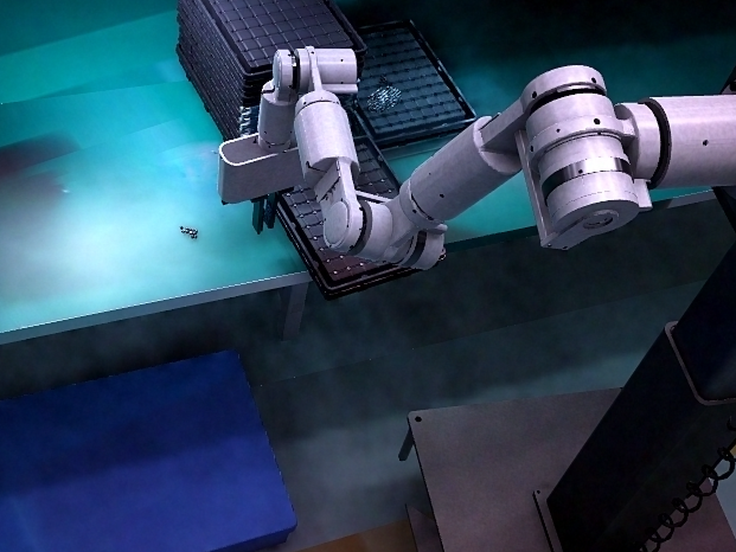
Estimate the true distance between the point at (x=309, y=348) and the point at (x=539, y=483). (Unit: feet) Roughly is fine. -> 2 ft.
Checking: how far is the point at (x=309, y=348) from my camera right now? (Unit: feet) Roughly is fine. -> 8 ft.
If I'm looking through this camera, how far away is the point at (x=632, y=462)? (Unit: feet) Roughly is fine. -> 5 ft.
Give the depth of the point at (x=539, y=483) relative to the camera. (Unit: feet) Roughly is fine. -> 7 ft.
